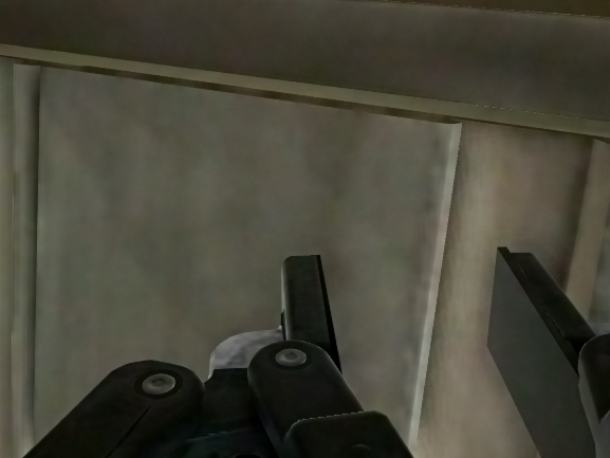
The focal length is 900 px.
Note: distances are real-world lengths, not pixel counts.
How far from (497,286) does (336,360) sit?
1.94 inches

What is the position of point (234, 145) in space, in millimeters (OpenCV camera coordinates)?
(-16, -19, 207)

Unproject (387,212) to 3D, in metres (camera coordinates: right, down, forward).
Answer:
(0.017, -0.003, 0.191)

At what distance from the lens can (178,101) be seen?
213mm

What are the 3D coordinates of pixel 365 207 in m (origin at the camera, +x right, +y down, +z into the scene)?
(0.013, -0.004, 0.193)

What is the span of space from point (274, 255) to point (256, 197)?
0.046 feet

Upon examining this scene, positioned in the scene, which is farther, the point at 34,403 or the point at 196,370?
the point at 34,403

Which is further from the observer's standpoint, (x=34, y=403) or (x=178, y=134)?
(x=34, y=403)

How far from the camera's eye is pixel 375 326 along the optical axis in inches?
7.71

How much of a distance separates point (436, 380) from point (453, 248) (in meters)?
0.03

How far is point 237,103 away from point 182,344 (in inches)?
2.44

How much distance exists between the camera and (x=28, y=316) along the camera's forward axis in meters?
0.25

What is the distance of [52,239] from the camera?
23.9 cm

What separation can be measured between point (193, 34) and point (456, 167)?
0.07m

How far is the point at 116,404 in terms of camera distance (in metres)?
0.11

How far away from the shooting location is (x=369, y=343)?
0.647 ft

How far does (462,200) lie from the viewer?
197 millimetres

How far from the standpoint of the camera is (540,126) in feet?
0.74

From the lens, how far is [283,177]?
0.662 feet

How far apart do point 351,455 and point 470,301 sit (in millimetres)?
110
